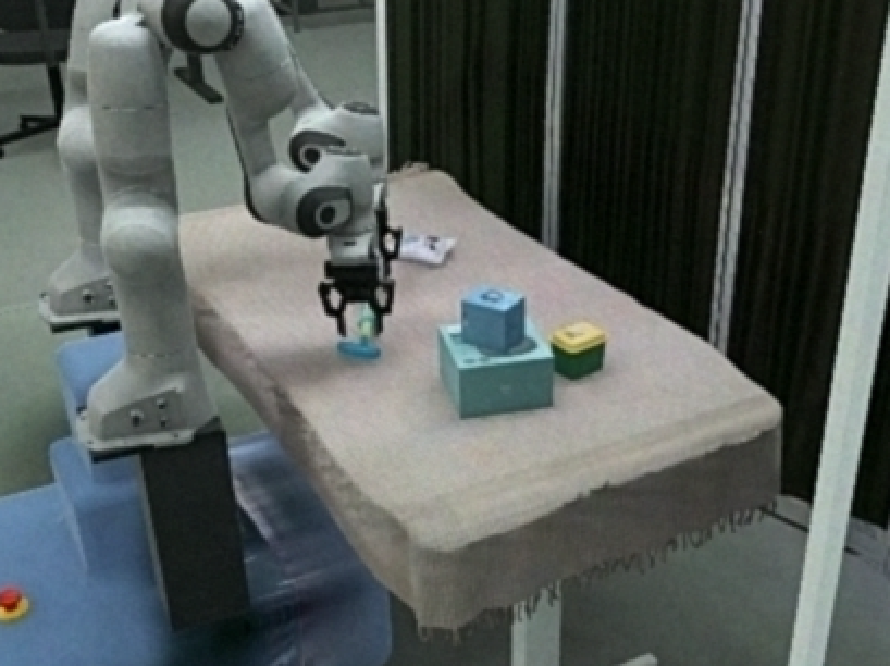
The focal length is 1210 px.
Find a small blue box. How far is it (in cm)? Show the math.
Pixel: (492, 314)
Opposite edges: (461, 319), (524, 319)
Apparent size = 524 - 461 = 63 px
Physical size ~ 10.5 cm
Distance from the camera = focal length * physical size / apparent size = 1210 * 10.5 / 63 = 201.7 cm
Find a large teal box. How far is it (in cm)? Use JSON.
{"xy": [532, 360], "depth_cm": 198.8}
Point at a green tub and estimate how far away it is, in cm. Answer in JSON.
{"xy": [571, 360], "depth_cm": 210.3}
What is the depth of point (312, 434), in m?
2.020
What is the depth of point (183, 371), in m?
1.923
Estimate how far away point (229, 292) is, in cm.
243.7
